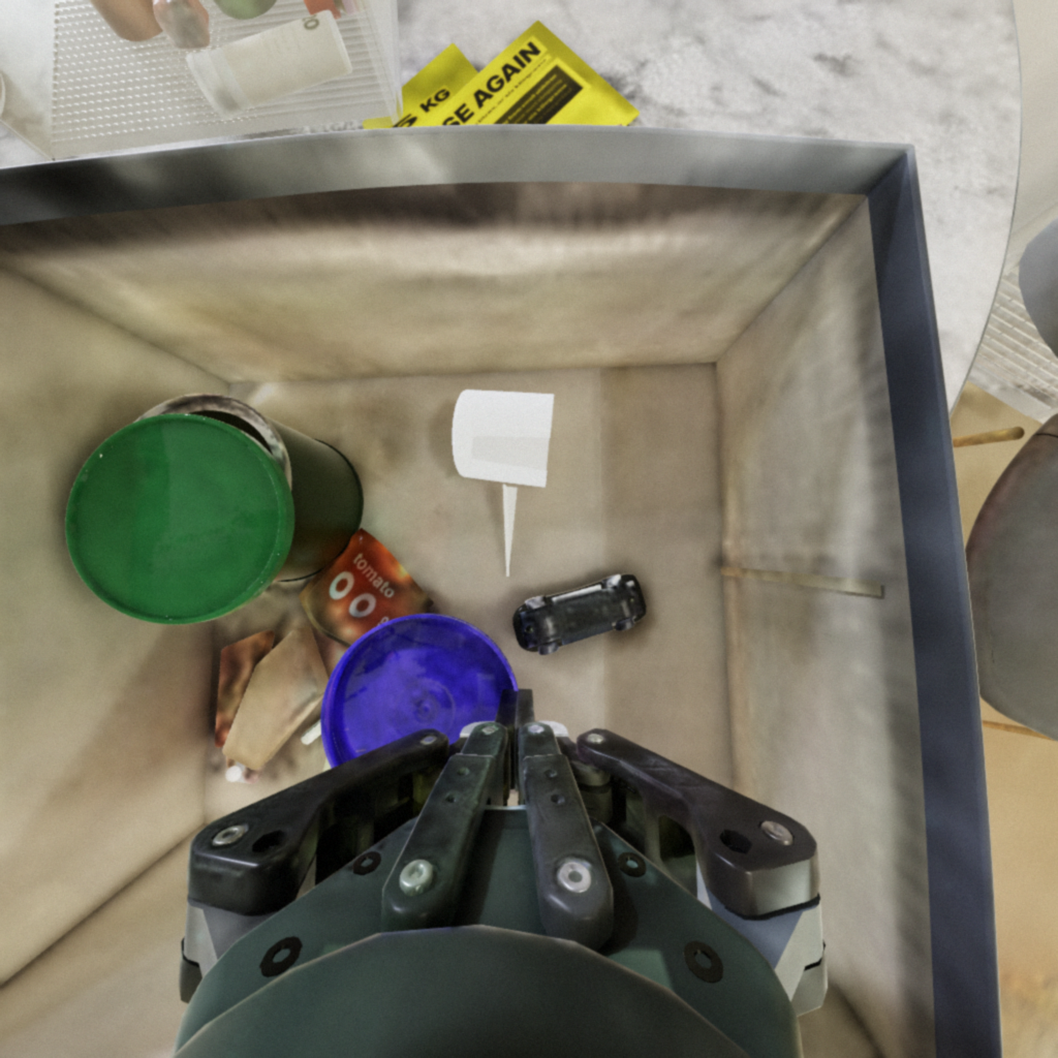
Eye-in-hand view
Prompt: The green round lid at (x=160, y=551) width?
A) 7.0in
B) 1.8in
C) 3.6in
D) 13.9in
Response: C

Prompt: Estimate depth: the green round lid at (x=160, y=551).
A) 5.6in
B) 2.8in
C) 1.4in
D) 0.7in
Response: A

